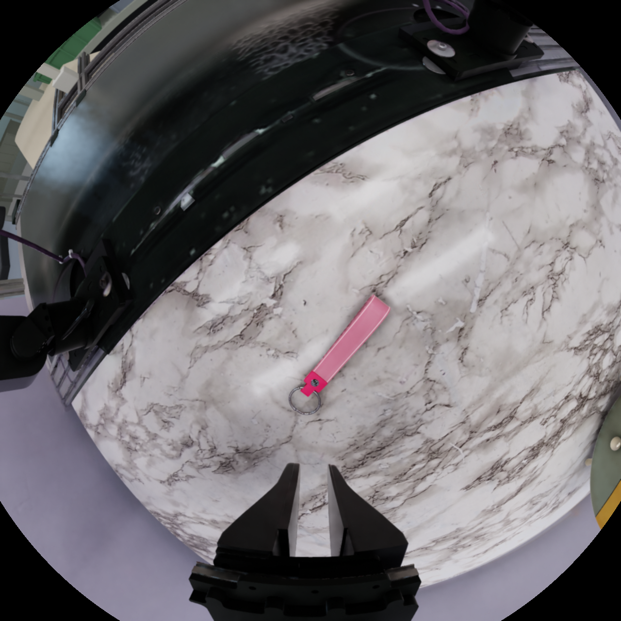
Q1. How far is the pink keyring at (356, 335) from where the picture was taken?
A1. 19.0 cm

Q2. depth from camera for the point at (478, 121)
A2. 15.5 cm

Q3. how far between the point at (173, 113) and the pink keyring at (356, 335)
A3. 32.0 cm

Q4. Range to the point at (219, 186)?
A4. 20.4 cm

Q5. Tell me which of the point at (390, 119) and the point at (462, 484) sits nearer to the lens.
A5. the point at (390, 119)

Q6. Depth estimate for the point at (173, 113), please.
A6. 20.0 cm

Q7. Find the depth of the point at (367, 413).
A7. 21.2 cm

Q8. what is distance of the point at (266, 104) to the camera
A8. 18.5 cm

